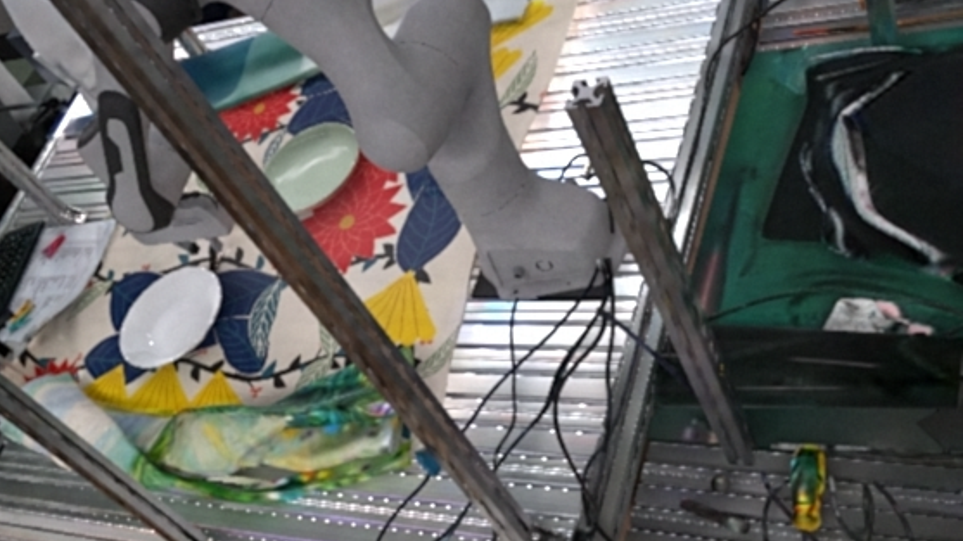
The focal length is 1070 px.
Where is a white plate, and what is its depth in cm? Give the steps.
Pixel: (147, 336)
Edges: (128, 360), (214, 274)
Size in the image = √((214 − 128)² + (360 − 274)²) = 122 px
Physical size ≈ 20.1 cm
Distance = focal length × physical size ÷ size in the image = 1070 × 20.1 ÷ 122 = 176.3 cm
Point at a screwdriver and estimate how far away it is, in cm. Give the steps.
Pixel: (808, 490)
Edges: (807, 445), (807, 530)
Size in the image = 530 − 445 = 85 px
Physical size ≈ 9.8 cm
Distance = focal length × physical size ÷ size in the image = 1070 × 9.8 ÷ 85 = 123.4 cm
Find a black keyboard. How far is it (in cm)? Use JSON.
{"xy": [14, 251], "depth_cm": 213.6}
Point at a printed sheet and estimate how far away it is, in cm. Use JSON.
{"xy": [42, 292], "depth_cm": 203.9}
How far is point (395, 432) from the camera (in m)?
1.447
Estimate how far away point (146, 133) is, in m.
1.448
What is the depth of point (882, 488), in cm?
113.7
